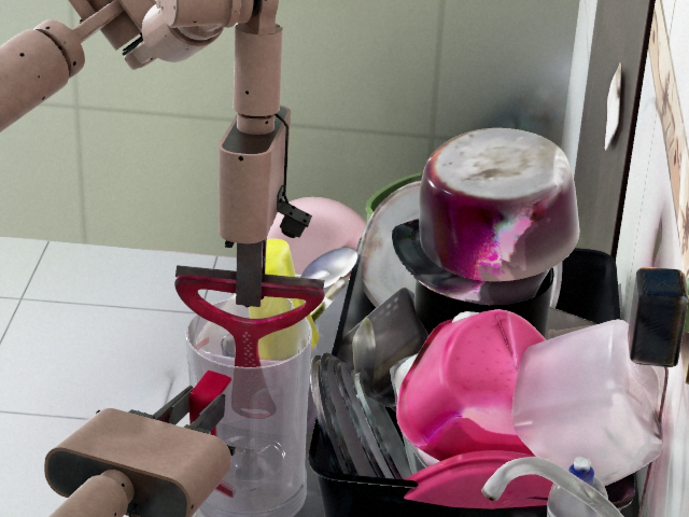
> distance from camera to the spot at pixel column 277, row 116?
5.1 feet
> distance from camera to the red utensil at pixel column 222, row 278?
5.3 feet
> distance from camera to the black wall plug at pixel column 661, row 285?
4.6 feet
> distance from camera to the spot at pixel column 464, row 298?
5.7 feet
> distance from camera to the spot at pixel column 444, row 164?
5.7 feet
